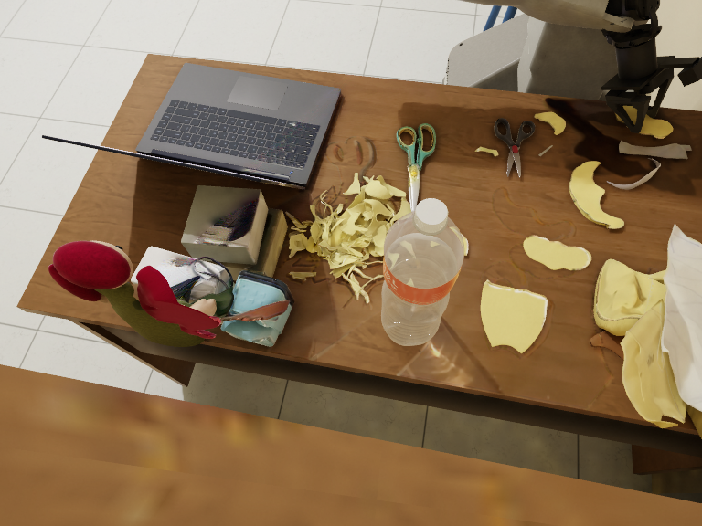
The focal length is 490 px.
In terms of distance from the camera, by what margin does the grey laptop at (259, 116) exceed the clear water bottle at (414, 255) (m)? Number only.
0.453
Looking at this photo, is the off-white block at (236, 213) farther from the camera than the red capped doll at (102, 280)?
yep
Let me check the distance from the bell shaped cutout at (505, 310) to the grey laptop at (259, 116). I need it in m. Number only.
0.569
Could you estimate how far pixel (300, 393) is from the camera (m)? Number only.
1.377
